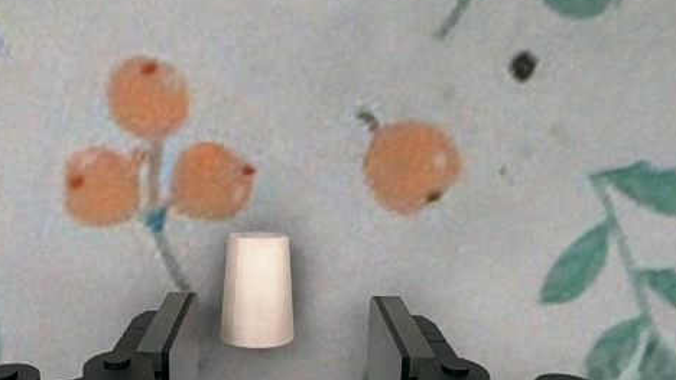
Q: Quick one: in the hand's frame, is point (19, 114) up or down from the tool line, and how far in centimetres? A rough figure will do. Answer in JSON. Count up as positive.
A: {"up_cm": 5}
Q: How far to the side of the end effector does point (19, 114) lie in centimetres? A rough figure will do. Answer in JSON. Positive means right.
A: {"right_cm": -7}
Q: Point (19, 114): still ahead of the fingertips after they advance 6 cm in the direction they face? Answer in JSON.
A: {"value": false}
